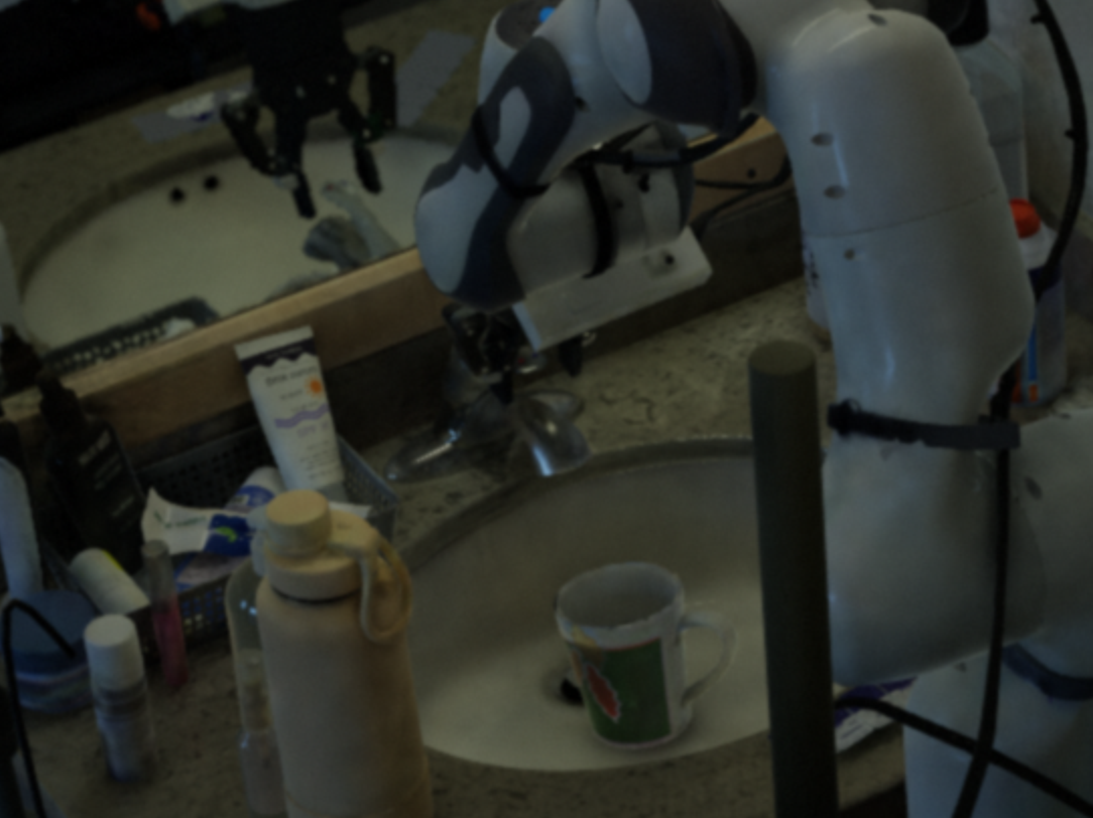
[request] I'm wondering whether the mug at pixel (603, 605) is less wide than 0.2 ft.
[reply] No
[request] What's the range from the camera to the mug at pixel (603, 605)? Answer in a sentence.
[reply] From where the picture was taken, the mug at pixel (603, 605) is about 10.0 ft away.
[request] i need the depth for the beige bottle at pixel (345, 786)
Answer in a sentence.
[reply] The range from the camera to the beige bottle at pixel (345, 786) is 8.8 ft.
